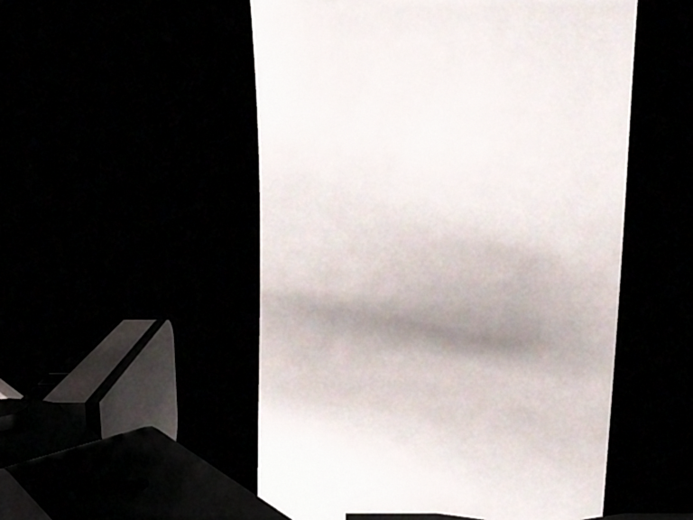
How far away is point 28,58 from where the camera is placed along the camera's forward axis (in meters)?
0.14

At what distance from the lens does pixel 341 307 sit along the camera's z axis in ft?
0.48

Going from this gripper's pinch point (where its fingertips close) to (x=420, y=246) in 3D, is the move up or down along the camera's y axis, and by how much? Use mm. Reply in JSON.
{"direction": "up", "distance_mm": 20}

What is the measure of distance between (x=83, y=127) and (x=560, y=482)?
0.370 feet

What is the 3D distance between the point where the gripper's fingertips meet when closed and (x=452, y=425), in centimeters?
2.4

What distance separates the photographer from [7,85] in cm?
14.1

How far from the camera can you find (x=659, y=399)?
0.494ft

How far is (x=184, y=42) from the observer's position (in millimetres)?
138

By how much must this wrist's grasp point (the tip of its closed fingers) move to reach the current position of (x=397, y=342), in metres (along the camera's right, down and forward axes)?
(-0.006, -0.002, 0.016)

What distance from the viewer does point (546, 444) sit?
15.1cm

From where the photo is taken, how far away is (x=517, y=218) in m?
0.14

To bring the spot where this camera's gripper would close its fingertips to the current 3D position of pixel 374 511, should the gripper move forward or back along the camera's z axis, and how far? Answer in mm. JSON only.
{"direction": "forward", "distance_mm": 23}

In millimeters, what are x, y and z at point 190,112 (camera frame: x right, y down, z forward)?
(-28, -27, 141)

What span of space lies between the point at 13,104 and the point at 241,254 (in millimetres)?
49

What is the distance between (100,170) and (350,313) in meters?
0.05

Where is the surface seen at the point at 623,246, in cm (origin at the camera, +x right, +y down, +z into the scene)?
(5.1, -0.2, 14.5)

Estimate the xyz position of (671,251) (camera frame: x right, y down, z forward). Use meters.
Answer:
(0.060, -0.002, 0.145)

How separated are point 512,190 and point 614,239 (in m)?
0.02

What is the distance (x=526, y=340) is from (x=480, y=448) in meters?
0.02

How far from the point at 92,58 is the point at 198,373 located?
0.06 meters

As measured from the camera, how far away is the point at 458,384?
14.9 cm

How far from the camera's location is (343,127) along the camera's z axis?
13.9 centimetres
